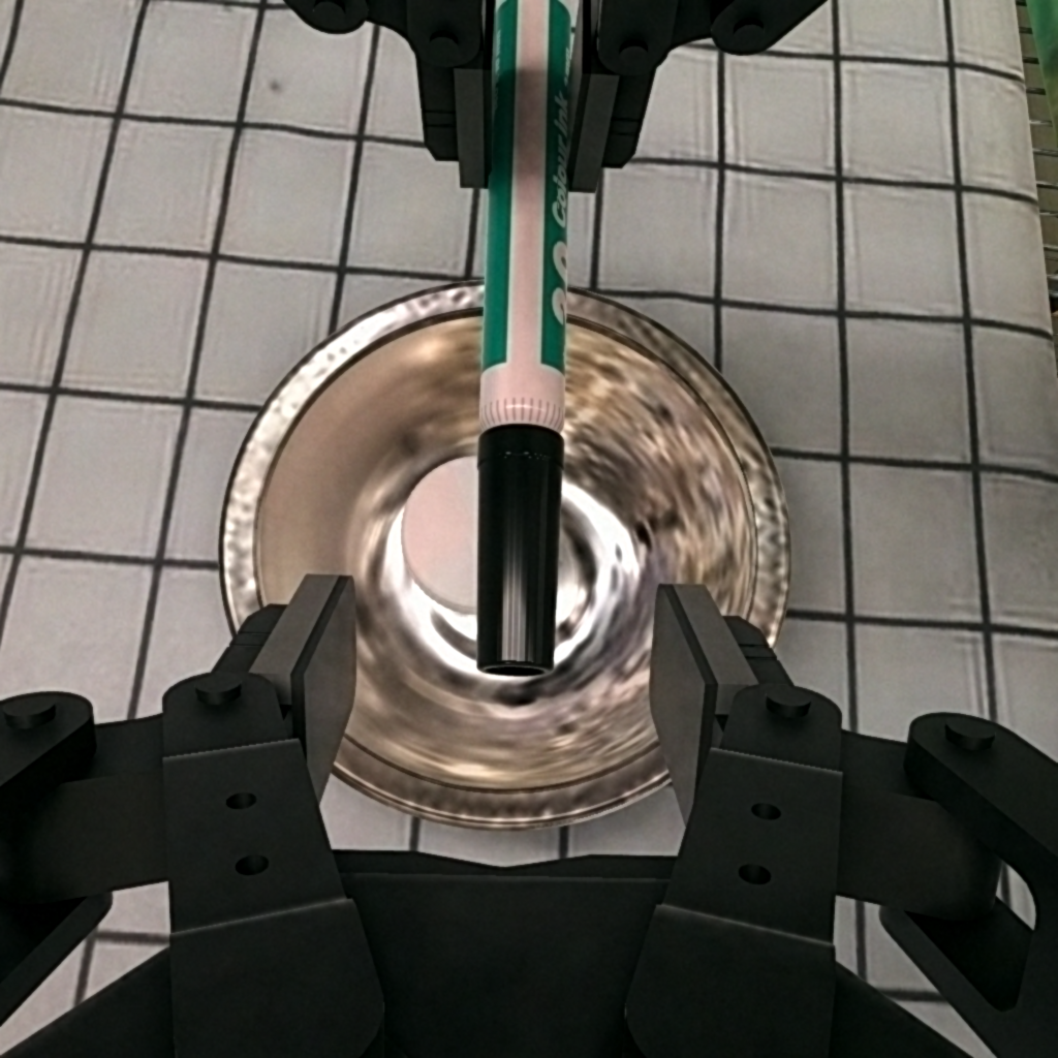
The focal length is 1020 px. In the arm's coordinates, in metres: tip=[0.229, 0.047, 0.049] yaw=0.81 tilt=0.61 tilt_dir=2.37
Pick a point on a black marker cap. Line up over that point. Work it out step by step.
Black marker cap: at (511, 551)
Going straight down, the gripper lands at: (495, 727)
Gap right in the picture: about 0.001 m
Gap up in the picture: about 0.020 m
Picture right, in the arm's axes = (cos(yaw), sin(yaw)) = (cos(0.81), sin(0.81)) = (0.689, 0.724)
Picture up, in the arm's axes = (-sin(yaw), cos(yaw)) = (-0.724, 0.689)
Move = gap right * picture right + gap up * picture up = 0.001 * (0.689, 0.724) + 0.020 * (-0.724, 0.689) = (-0.014, 0.015) m
New position = tip + move = (0.229, 0.047) + (-0.014, 0.015) = (0.215, 0.062) m
Distance to move = sqrt((-0.014)^2 + 0.015^2) = 0.021 m
Lined up to begin with (within 0.02 m)? 0.021 >= 0.02, so no
